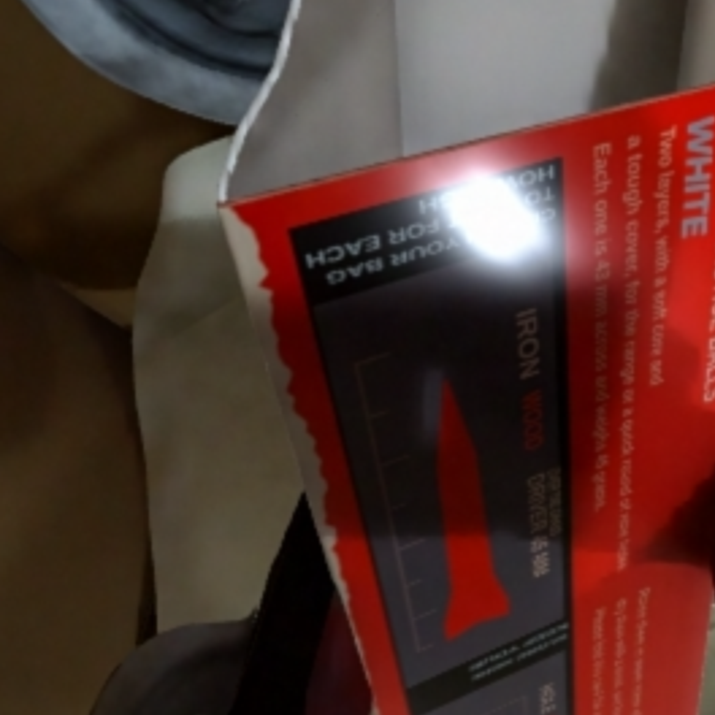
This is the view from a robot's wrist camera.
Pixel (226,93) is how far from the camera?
Around 12.0 in.
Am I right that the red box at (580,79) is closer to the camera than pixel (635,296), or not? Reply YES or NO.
NO.
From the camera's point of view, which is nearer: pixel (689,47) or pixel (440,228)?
Pixel (440,228).
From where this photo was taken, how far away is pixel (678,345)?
Around 2.8 in.
